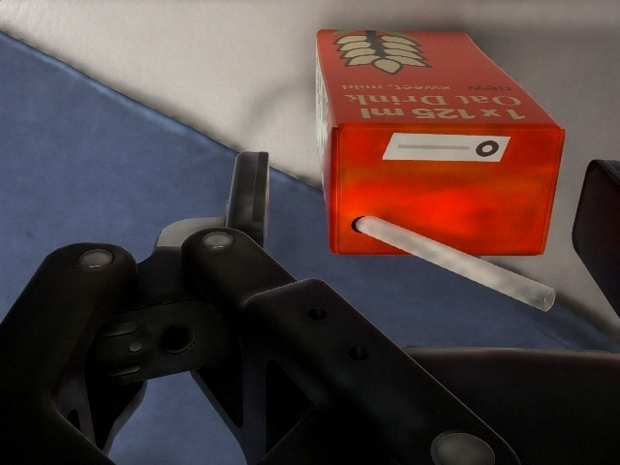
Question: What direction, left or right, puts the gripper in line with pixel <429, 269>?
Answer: right

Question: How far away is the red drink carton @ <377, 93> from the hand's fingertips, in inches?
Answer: 0.9in

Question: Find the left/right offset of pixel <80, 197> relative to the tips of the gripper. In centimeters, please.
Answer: left by 10.2cm

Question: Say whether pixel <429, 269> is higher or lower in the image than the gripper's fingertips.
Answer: lower

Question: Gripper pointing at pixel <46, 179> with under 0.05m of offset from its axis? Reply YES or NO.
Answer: NO

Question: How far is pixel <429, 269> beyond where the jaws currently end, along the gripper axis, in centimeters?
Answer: 7.2cm

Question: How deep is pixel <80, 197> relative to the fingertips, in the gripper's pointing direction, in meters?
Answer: 0.072m

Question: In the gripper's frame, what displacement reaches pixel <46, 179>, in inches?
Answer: left by 4.4in, then down by 1.2in, then forward by 2.8in

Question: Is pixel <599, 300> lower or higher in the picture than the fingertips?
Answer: lower

